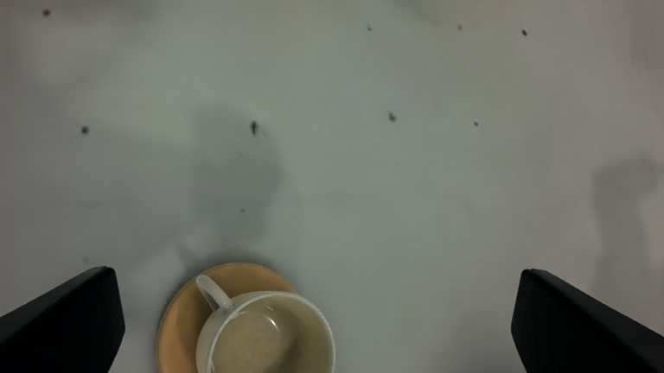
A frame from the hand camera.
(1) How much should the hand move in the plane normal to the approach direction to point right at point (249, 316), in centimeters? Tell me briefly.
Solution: The gripper should go 3.6 cm left and 7.1 cm down.
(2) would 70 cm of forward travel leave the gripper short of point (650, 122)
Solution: No.
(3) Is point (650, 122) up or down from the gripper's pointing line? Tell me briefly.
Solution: Shift down.
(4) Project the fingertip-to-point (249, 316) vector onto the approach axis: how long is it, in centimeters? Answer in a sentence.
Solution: The gripper's remaining advance to be level with point (249, 316) is 8.3 cm.
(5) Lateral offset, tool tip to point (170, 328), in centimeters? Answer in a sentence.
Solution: To line the gripper up with point (170, 328), it needs to move 6.9 cm left.
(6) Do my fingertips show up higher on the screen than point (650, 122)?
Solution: No.
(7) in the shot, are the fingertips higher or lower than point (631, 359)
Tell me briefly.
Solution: The fingertips are higher in the shot.
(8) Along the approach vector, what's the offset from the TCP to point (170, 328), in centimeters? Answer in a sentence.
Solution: The gripper's remaining advance to be level with point (170, 328) is 7.1 cm.
